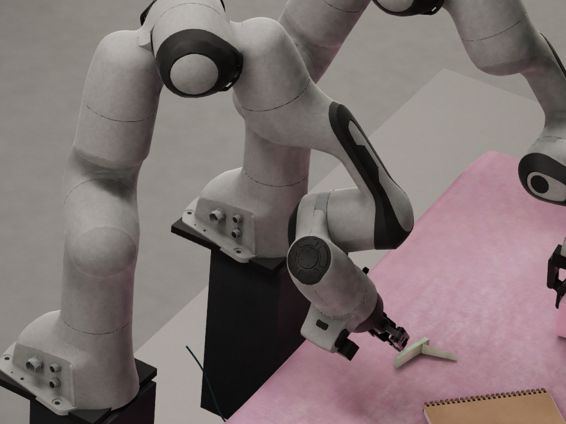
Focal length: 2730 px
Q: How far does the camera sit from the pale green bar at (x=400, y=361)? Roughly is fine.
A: ~4.3 m.
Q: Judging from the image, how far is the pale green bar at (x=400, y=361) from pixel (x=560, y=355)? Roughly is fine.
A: ~0.3 m.
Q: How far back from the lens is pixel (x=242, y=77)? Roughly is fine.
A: ~3.9 m.
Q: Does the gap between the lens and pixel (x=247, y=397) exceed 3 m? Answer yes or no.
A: Yes.
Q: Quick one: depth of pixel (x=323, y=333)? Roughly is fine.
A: ~4.1 m.
